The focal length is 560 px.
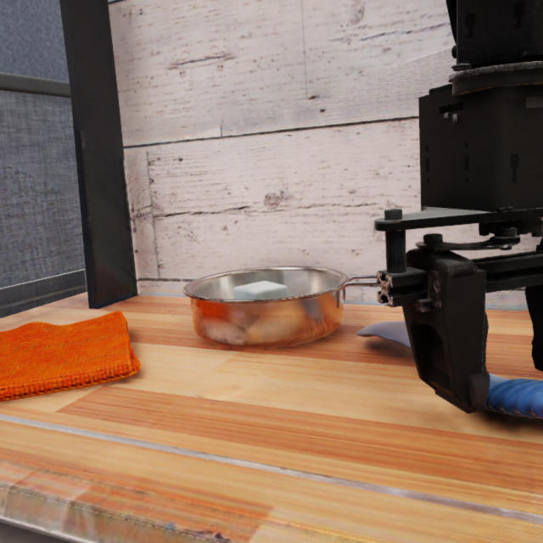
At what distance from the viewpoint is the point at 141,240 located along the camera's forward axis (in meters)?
0.458

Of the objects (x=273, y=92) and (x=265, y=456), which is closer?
(x=265, y=456)

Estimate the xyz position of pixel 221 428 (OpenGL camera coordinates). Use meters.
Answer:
(-0.019, -0.060, -0.215)

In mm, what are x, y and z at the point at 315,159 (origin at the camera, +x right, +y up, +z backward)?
(30, 76, -381)

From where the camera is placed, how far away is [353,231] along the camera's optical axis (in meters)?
0.379

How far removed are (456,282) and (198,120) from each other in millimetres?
285

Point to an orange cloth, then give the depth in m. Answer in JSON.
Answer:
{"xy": [36, 360], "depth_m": 0.289}

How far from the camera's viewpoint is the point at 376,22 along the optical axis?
347 millimetres

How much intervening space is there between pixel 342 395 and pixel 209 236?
0.221m

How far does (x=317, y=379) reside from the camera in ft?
0.841

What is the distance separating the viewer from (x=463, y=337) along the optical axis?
0.599 feet

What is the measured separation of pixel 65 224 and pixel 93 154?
12.2 centimetres

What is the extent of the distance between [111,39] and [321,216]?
216 millimetres

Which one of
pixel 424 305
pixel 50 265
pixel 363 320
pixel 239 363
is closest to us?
pixel 424 305

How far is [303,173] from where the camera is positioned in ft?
1.268

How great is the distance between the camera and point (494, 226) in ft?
0.630

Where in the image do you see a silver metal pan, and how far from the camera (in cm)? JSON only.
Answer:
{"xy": [324, 299], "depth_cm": 30.9}

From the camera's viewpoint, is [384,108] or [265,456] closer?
[265,456]

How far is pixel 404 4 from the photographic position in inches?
13.31
